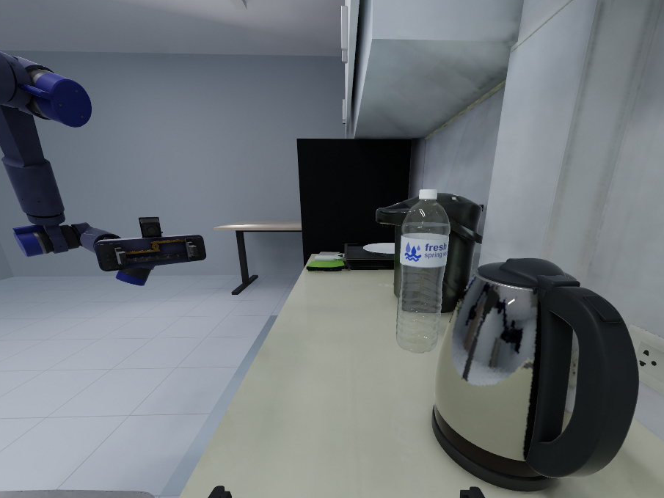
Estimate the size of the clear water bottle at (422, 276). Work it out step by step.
Physical span ~ 29.6 cm
Edge pixels: (418, 353), (427, 197)
Span in the image = sqrt((427 - 418)**2 + (353 - 197)**2) = 156 px
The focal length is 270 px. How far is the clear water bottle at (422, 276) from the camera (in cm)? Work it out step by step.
Depth = focal length * physical span / span in the image = 270 * 29.6 / 156 = 51.2 cm
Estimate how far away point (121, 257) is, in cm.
37.6
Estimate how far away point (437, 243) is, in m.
0.480
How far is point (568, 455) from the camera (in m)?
0.224
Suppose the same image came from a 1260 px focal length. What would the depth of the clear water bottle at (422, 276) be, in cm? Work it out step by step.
Depth = focal length * physical span / span in the image = 1260 * 29.6 / 156 = 239.1 cm
